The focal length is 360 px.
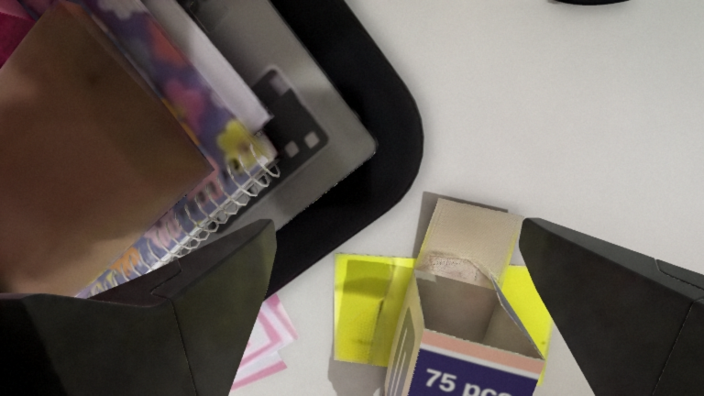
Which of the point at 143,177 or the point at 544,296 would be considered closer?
the point at 544,296

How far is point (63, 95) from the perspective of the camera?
0.152 metres

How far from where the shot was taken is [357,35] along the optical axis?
0.178 m

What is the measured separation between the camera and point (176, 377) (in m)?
0.062

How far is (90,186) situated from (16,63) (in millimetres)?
59

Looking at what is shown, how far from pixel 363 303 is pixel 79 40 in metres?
0.193

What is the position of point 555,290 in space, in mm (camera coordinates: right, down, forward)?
(52, 23, 91)

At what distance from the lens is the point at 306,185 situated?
0.186m

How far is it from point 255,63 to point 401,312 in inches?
6.34

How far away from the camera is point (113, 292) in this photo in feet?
0.206

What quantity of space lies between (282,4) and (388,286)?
0.545 feet

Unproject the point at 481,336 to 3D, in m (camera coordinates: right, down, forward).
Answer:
(0.077, 0.083, 0.214)

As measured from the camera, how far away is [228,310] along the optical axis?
0.262 ft

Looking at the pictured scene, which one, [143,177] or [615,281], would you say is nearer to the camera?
[615,281]

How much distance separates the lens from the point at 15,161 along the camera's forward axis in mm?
157

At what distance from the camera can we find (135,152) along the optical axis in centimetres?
15.8

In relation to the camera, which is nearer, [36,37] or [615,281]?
[615,281]
